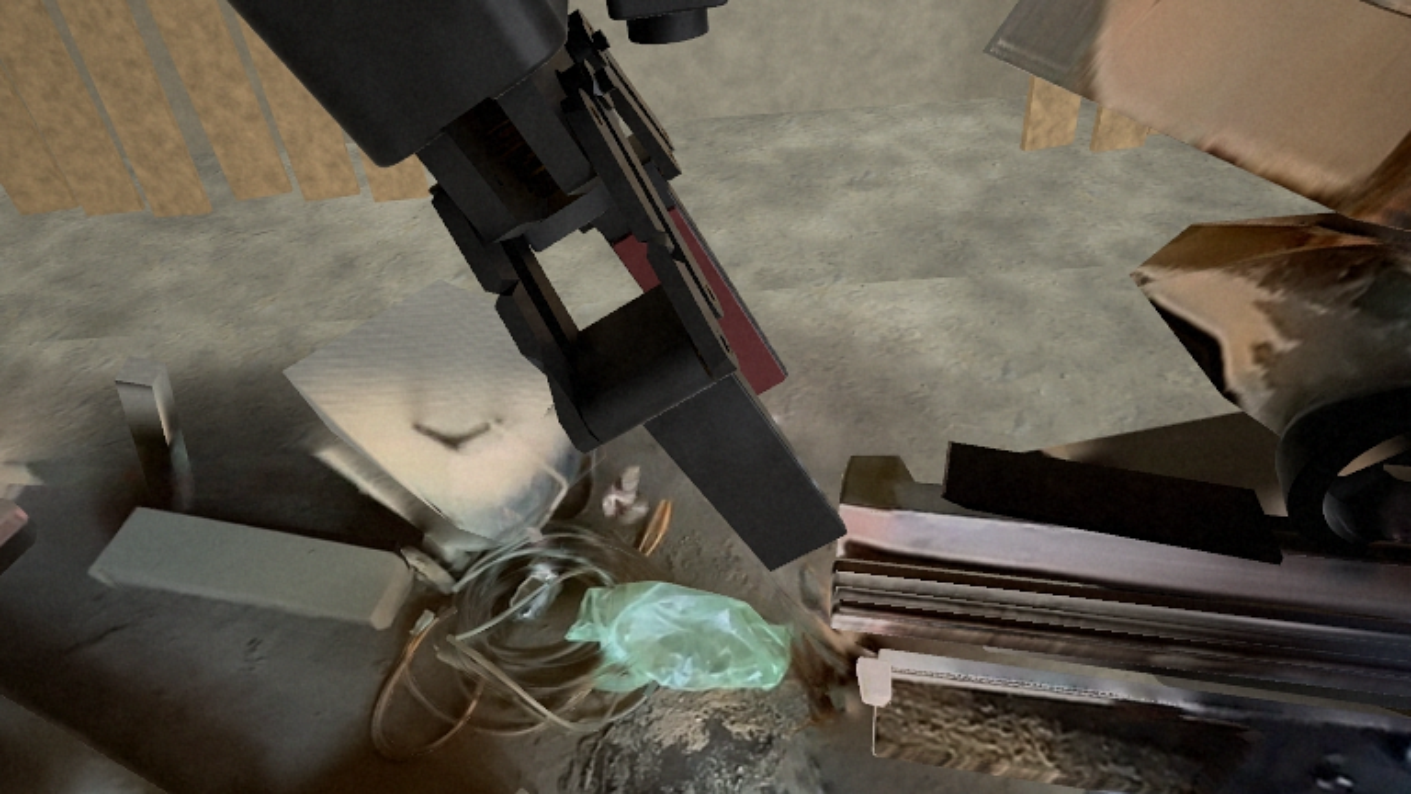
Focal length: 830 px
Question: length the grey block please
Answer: 0.59 m.

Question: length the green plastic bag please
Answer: 0.30 m.

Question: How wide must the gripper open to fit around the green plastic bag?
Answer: 0.17 m.

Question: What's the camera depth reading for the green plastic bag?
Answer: 1.43 m.

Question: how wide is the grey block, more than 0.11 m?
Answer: Yes.

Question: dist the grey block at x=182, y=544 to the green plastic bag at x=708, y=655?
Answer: 1.03 m.

